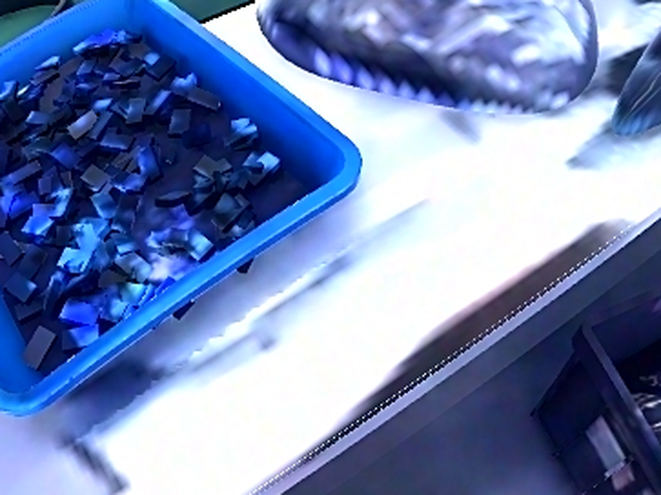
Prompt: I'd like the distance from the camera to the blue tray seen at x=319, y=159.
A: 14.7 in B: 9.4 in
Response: A: 14.7 in

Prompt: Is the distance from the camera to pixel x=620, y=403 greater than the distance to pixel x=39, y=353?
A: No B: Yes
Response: B: Yes

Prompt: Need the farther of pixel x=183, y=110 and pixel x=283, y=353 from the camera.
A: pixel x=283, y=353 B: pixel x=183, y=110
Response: B: pixel x=183, y=110

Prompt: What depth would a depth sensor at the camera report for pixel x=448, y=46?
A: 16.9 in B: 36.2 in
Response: A: 16.9 in

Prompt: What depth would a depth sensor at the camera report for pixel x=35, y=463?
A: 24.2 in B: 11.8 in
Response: B: 11.8 in

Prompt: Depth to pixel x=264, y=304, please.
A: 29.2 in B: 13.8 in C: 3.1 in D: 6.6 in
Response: B: 13.8 in

